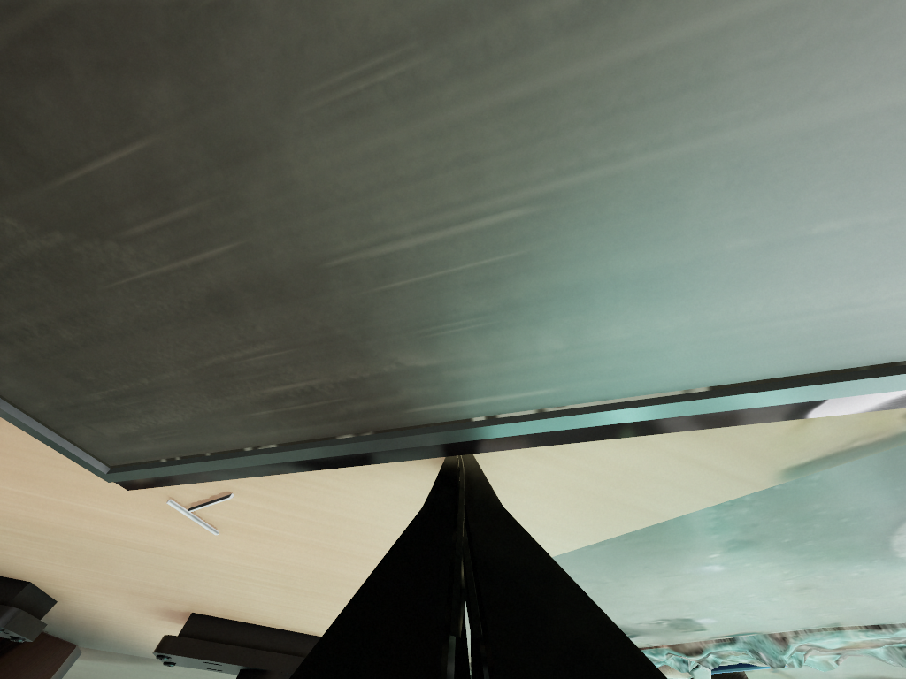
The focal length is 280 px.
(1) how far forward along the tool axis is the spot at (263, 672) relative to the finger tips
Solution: About 5.8 cm, forward only.
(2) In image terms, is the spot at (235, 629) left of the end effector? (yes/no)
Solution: Yes
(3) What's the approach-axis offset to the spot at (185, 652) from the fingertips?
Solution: Around 6.0 cm to go.
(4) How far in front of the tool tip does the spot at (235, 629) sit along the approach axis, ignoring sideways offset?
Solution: 7.8 cm ahead.
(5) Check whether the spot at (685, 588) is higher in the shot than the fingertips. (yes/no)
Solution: No.
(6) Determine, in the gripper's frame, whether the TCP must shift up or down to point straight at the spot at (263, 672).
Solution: It's down.
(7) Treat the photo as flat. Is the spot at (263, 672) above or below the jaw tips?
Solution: In the photo, the spot at (263, 672) is below the jaw tips.
